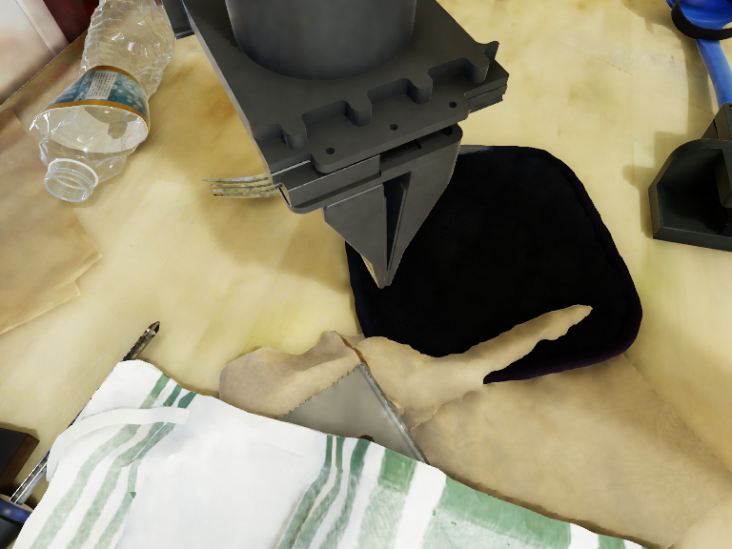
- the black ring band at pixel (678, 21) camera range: 38 cm.
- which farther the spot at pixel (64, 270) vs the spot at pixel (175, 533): The spot at pixel (64, 270).
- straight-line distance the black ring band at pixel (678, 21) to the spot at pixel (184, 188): 42 cm.
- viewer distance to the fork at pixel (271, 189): 32 cm.
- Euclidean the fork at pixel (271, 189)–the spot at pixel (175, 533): 21 cm.
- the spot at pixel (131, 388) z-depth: 23 cm.
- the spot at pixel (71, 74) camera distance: 41 cm.
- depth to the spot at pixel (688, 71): 37 cm.
